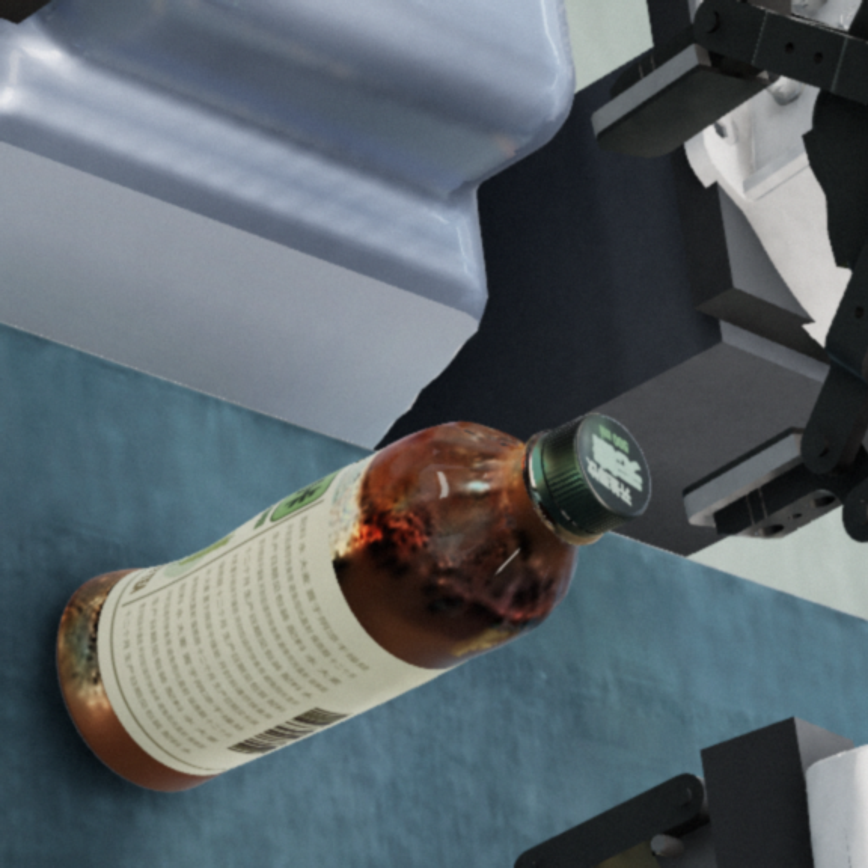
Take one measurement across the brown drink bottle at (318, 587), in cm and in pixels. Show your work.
Real span ~ 6.3 cm
Opposite edges: (280, 502), (373, 708)
Apparent span = sqrt((373 - 280)**2 + (708 - 502)**2) = 226 px
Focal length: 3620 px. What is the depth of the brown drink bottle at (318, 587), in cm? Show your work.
Depth = focal length * real span / apparent span = 3620 * 6.3 / 226 = 100.9 cm
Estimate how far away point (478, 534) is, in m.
0.96
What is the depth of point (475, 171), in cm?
133.8
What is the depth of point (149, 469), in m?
1.12
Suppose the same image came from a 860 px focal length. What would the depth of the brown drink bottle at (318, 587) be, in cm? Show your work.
Depth = focal length * real span / apparent span = 860 * 6.3 / 226 = 24.0 cm
